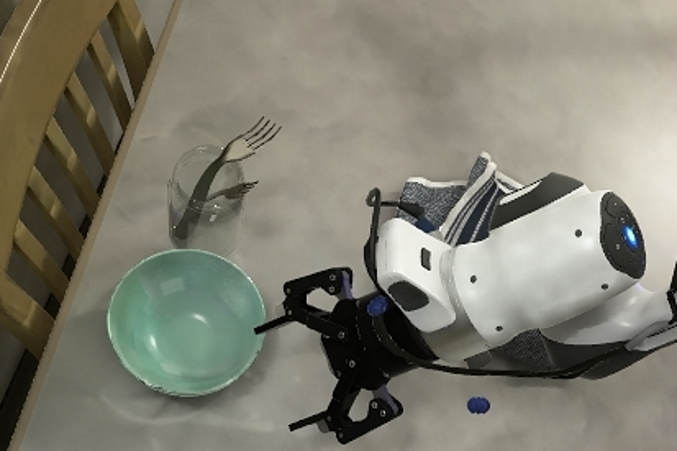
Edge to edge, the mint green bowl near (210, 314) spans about 150 millimetres.
